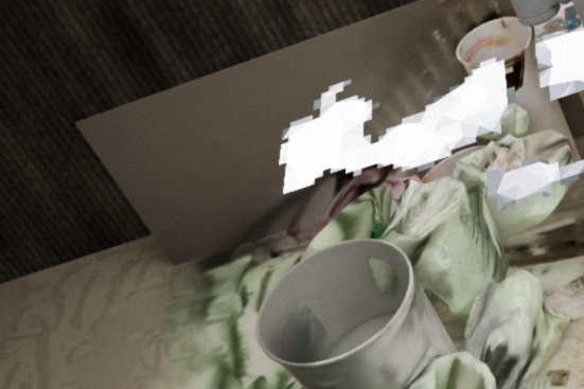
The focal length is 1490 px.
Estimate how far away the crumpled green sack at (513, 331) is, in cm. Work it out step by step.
True span ≈ 30.3 cm
Opposite edges: (481, 290), (541, 367)
Apparent span = √((541 - 481)² + (367 - 290)²) = 98 px
Distance from the camera = focal length · true span / apparent span = 1490 · 30.3 / 98 = 460.7 cm
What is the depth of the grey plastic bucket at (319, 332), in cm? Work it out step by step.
True span ≈ 44.5 cm
Opposite edges: (302, 386), (413, 272)
Apparent span = √((413 - 302)² + (386 - 272)²) = 159 px
Distance from the camera = focal length · true span / apparent span = 1490 · 44.5 / 159 = 417.0 cm
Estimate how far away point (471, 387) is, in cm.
404.3
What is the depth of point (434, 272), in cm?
446.8
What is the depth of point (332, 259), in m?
4.41
